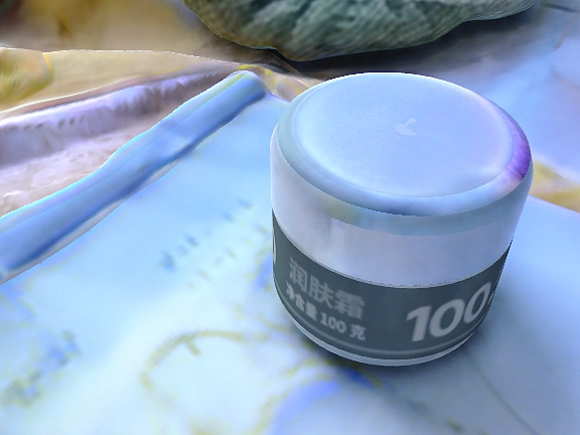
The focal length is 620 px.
Query: Estimate the real-world distance between the short white cylindrical container at (305,295) and the spot at pixel (317,79). I need it in cm. Leave out the unit.
Result: 16
Query: Depth comparison between the spot at pixel (524,281) and the short white cylindrical container at (305,295): which is farther?
Result: spot at pixel (524,281)
Query: How much further away from here is the spot at pixel (101,209) than the spot at pixel (84,419) (cm)? Leave out the unit.
Result: 5
Query: Work out whether the spot at pixel (82,201) or the spot at pixel (53,320) is the more distant one.
Result: spot at pixel (82,201)
